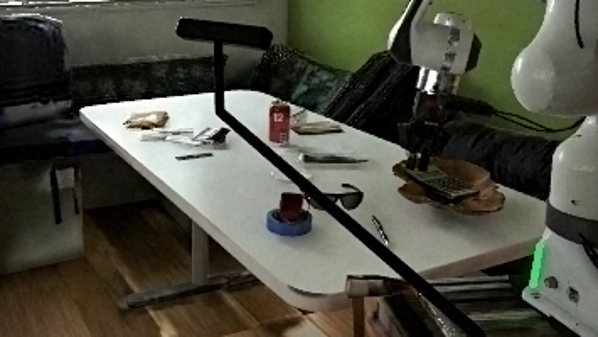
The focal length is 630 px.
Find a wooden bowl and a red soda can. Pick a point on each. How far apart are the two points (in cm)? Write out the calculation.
Wooden bowl: at (472, 209), depth ≈ 131.4 cm
Red soda can: at (275, 123), depth ≈ 189.8 cm
Offset across the image ≈ 38.7 cm
Depth offset = 189.8 − 131.4 = 58.4 cm
Total distance = √(offset across the image² + depth offset²) = √(38.7² + 58.4²) = 70.1 cm
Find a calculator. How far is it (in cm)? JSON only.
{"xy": [453, 187], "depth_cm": 146.2}
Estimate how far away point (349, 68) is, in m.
3.062
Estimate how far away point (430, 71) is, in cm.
138.1
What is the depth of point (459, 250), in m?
1.235
